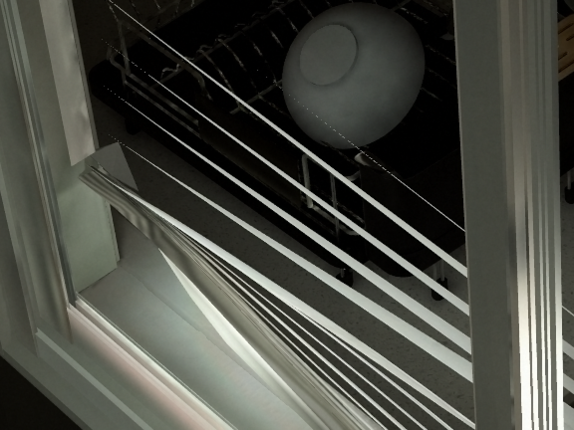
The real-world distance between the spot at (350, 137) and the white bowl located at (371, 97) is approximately 0.05 m.
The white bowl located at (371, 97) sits 2.56 m from the camera.
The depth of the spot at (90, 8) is 2.95 m.
